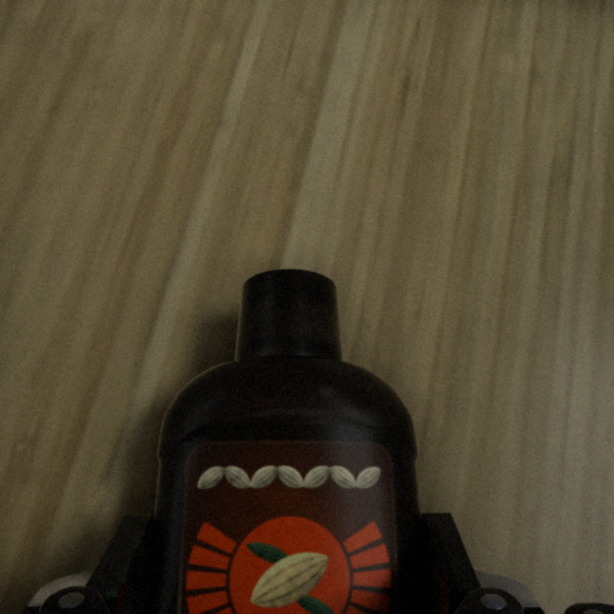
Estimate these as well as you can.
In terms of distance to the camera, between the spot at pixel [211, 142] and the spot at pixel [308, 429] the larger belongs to the spot at pixel [211, 142].
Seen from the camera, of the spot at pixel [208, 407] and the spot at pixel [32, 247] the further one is the spot at pixel [32, 247].
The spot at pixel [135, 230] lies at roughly 23.5 cm from the camera.
